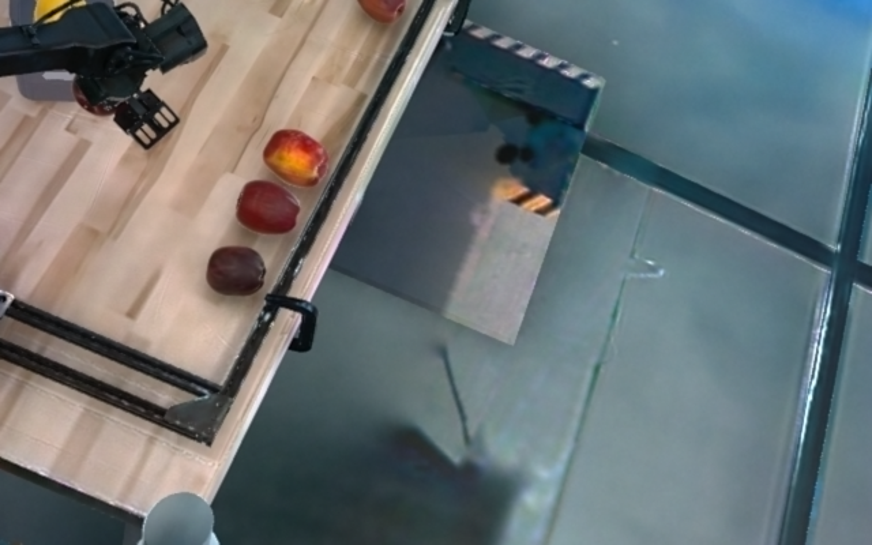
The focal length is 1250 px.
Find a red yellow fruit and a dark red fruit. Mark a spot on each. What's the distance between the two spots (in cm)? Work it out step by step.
Red yellow fruit: pixel (309, 161), depth ≈ 170.9 cm
Dark red fruit: pixel (275, 206), depth ≈ 165.6 cm
Gap across the image ≈ 7.6 cm
Depth gap = 170.9 - 165.6 = 5.3 cm
Total distance = sqrt(gap across the image^2 + depth gap^2) = sqrt(7.6^2 + 5.3^2) = 9.3 cm
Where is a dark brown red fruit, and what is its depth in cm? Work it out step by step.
Position in the image: (228, 277)
Edges: (206, 271), (266, 271)
Apparent size = 266 - 206 = 60 px
Real size ≈ 8.0 cm
Depth = focal length * real size / apparent size = 1250 * 8.0 / 60 = 166.7 cm
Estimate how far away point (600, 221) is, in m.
2.993
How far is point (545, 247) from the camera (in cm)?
290.3
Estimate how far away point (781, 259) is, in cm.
307.1
